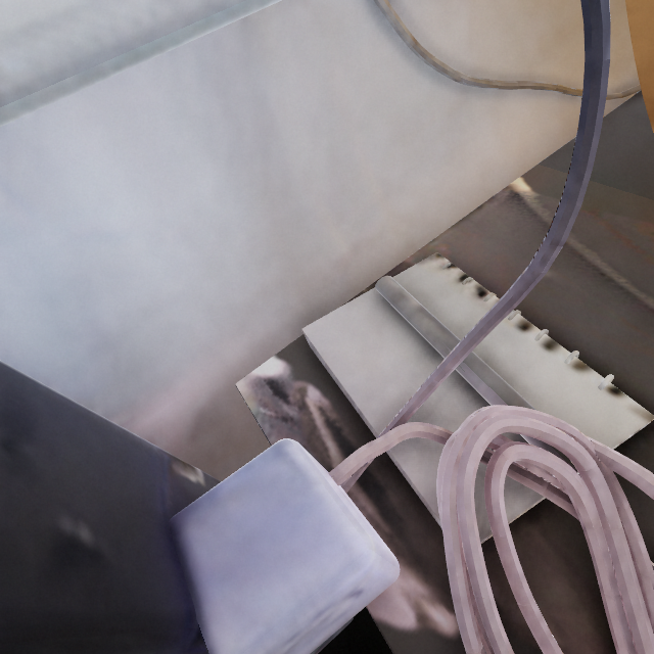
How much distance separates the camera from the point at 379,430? 12.7 centimetres
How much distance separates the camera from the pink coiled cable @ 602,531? 8.0 centimetres
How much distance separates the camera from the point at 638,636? 7.7 centimetres
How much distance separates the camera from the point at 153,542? 6.6 centimetres
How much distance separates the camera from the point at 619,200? 17.9 centimetres
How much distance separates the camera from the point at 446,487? 7.6 centimetres
